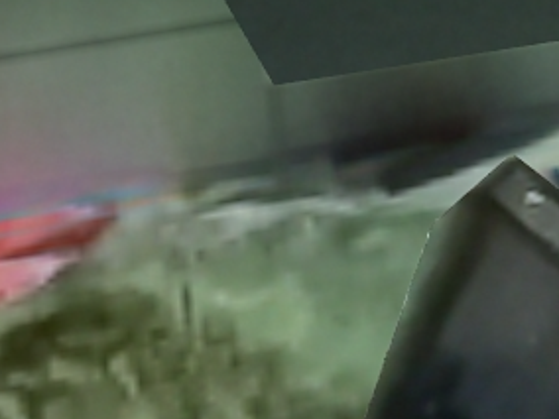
Prompt: Give me the depth of the spot at pixel <542, 203>.
A. 140 centimetres
B. 70 centimetres
Response: B. 70 centimetres

Prompt: Can you tell how far the spot at pixel <351, 30> is from the camera?
A. 74 centimetres
B. 521 centimetres
C. 142 centimetres
D. 272 centimetres
Response: A. 74 centimetres

Prompt: Under 200 centimetres from the camera, the spot at pixel <374, 46>?
A. Yes
B. No
Response: A. Yes

Prompt: What's the distance from my viewpoint to the spot at pixel <510, 235>?
A. 70 centimetres
B. 237 centimetres
C. 128 centimetres
Response: A. 70 centimetres

